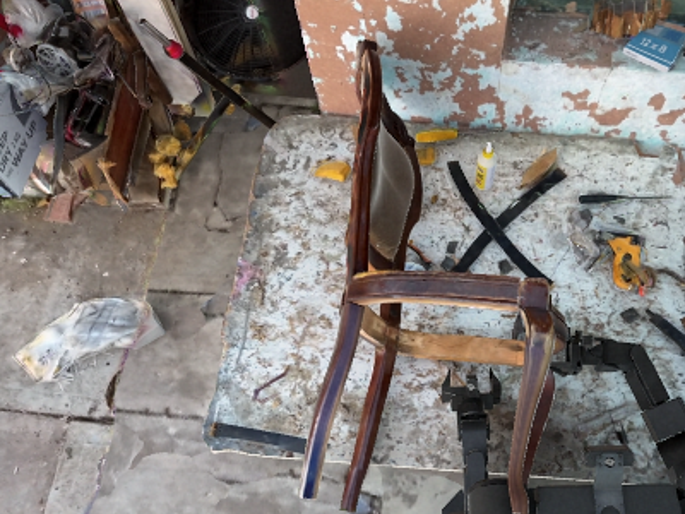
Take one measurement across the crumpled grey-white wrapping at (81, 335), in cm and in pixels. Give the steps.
Physical size: about 51.9 cm
Opposite edges: (19, 359), (152, 310)
Size in the image = sqrt((152 - 19)^2 + (359 - 310)^2) = 142 px
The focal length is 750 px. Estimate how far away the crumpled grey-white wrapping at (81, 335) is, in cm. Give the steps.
Depth = focal length * physical size / size in the image = 750 * 51.9 / 142 = 274.1 cm
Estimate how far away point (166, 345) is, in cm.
281.9
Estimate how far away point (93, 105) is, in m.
2.661
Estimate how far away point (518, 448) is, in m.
1.414
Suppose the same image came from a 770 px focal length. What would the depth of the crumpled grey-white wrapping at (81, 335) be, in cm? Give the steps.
Depth = focal length * physical size / size in the image = 770 * 51.9 / 142 = 281.4 cm
